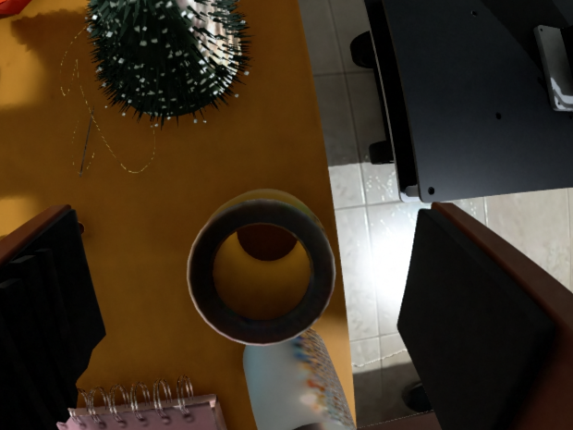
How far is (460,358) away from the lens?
4.6 centimetres

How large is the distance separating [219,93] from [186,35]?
0.147 feet

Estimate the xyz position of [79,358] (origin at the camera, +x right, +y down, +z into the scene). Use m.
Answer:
(-0.036, 0.024, 0.056)

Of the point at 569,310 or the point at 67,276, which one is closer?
the point at 569,310

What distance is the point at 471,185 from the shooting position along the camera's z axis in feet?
1.949

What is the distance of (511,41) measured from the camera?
23.29 inches

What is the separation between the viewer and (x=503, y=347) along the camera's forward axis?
0.036m

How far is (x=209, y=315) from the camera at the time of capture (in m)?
0.079

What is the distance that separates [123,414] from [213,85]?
0.539 feet

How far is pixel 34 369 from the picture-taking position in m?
0.041

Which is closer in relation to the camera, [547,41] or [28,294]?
[28,294]

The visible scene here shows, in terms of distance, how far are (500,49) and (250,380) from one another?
0.707 meters

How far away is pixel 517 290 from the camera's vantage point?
3.8 cm

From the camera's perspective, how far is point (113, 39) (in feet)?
0.303

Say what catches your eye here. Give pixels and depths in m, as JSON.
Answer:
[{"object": "yellow thread spool", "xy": [272, 296], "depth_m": 0.117}, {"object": "miniature green frosted tree", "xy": [175, 49], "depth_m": 0.098}]

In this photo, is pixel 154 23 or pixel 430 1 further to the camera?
pixel 430 1

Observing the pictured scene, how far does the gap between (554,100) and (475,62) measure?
0.179 metres

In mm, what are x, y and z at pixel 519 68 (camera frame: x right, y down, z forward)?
(429, -281, 594)
